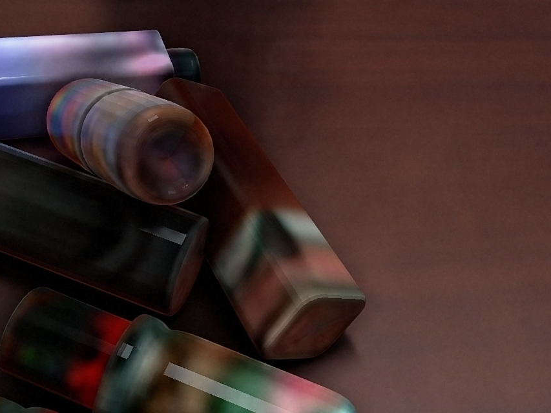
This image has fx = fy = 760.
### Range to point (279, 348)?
153 mm

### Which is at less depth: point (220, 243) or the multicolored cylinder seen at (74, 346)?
the multicolored cylinder seen at (74, 346)

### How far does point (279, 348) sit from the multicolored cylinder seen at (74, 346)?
41 mm

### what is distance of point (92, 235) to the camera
153 mm

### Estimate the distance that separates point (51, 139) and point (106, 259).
48 mm

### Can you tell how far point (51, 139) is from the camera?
187 mm

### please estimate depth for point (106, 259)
153 mm

